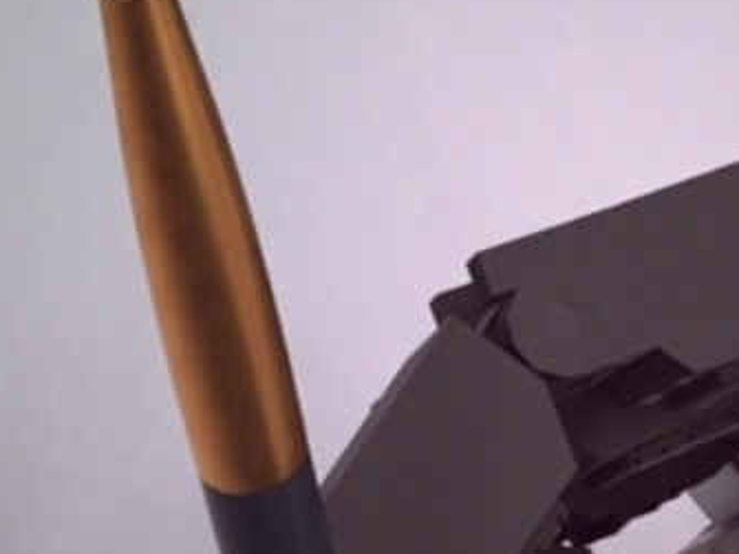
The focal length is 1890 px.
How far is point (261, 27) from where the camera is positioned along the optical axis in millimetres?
435

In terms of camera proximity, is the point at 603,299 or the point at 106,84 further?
the point at 106,84

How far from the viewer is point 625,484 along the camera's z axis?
24.9 centimetres

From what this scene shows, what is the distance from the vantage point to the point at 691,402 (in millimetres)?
206

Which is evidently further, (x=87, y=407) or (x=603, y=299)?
(x=87, y=407)

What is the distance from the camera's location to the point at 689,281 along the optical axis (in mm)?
194

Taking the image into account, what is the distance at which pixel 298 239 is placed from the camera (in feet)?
1.39

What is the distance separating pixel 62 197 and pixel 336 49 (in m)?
0.08

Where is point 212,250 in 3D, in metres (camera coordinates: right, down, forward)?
(-0.009, -0.001, 0.107)

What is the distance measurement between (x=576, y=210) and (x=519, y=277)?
269 mm

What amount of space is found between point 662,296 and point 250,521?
0.08m

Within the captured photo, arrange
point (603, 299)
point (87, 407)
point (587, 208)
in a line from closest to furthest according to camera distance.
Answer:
point (603, 299) → point (87, 407) → point (587, 208)

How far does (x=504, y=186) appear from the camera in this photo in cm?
45.1

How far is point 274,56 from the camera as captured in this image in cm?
43.5

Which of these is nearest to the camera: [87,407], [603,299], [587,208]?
[603,299]

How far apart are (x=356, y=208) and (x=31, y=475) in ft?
0.32

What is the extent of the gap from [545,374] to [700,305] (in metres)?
0.02

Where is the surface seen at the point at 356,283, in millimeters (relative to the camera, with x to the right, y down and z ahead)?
(-3, 2, 426)

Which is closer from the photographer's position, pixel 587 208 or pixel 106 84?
pixel 106 84

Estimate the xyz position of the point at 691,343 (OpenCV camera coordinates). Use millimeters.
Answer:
(33, 7, 193)

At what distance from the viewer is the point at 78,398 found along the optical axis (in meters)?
0.39

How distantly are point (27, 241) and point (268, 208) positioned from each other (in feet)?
0.18

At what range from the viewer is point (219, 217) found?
106mm
